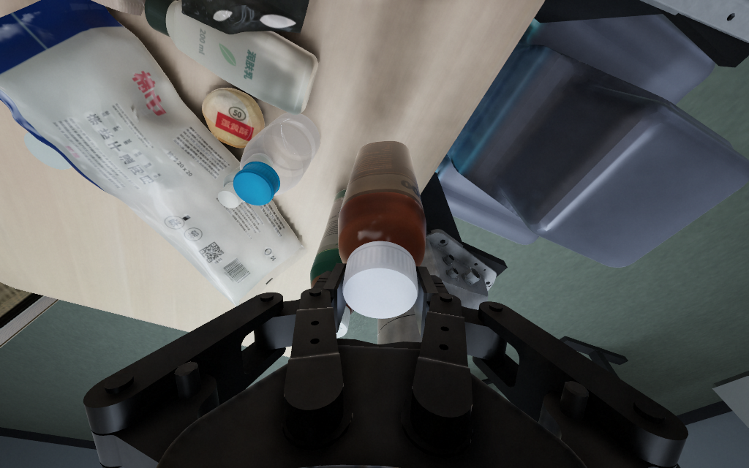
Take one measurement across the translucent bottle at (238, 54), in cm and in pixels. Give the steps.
True span ≈ 5.7 cm
Edges: (224, 80), (251, 31)
Span in pixels = √((251 − 224)² + (80 − 31)²) = 56 px
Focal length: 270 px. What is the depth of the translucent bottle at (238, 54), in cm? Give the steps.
Distance = focal length × true span ÷ span in pixels = 270 × 5.7 ÷ 56 = 27.5 cm
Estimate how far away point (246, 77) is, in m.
0.279
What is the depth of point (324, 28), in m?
0.283
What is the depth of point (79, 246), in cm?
48.3
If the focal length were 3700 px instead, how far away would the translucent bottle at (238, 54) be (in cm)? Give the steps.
Distance = focal length × true span ÷ span in pixels = 3700 × 5.7 ÷ 56 = 376.6 cm
